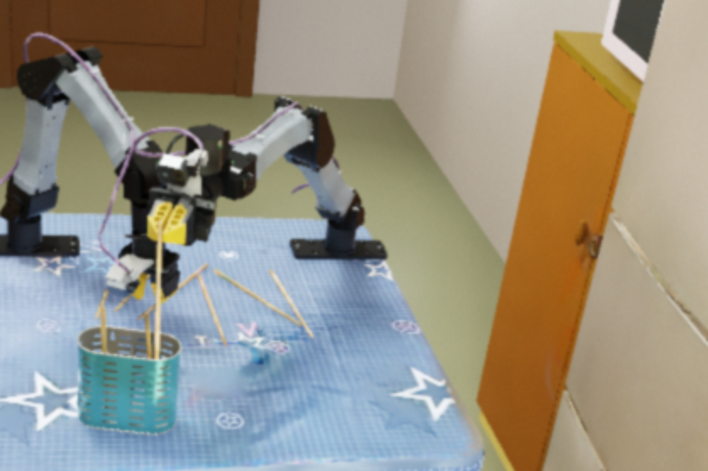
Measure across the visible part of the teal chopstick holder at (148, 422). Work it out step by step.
Real size ≈ 16.1 cm
Opposite edges: (124, 431), (129, 328)
Apparent size = √((129 - 124)² + (431 - 328)²) = 103 px
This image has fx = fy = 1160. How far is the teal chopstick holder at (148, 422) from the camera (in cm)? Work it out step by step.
Distance from the camera = focal length × real size / apparent size = 1160 × 16.1 / 103 = 181.3 cm
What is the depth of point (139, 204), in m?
1.995
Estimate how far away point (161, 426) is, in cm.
184.1
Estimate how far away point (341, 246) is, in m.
2.401
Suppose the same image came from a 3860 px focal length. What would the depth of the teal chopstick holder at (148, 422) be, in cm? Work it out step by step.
Distance from the camera = focal length × real size / apparent size = 3860 × 16.1 / 103 = 603.4 cm
